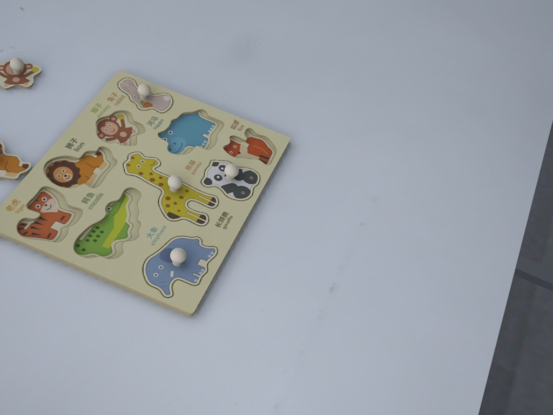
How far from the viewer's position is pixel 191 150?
2.440ft

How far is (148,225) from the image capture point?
26.70 inches

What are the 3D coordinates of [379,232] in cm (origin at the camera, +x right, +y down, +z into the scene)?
(9.0, 2.2, 72.7)

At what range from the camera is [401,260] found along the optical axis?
27.96 inches

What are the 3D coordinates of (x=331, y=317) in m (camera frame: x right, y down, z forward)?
(0.044, 0.087, 0.657)

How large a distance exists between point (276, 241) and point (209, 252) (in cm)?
6.1

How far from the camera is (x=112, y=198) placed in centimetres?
69.0

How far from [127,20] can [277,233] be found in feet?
1.004

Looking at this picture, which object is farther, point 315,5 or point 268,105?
point 315,5

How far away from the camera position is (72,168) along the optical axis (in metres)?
0.707

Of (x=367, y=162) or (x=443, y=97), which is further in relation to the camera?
(x=443, y=97)

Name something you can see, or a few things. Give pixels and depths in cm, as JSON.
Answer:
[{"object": "animal puzzle board", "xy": [63, 221], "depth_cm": 66.8}]

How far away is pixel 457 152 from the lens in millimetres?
816

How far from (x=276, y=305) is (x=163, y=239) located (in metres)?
0.106

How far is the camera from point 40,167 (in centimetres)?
69.8

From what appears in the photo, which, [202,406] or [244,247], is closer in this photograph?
[202,406]

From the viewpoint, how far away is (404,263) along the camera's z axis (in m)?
0.708

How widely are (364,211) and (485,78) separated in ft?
0.870
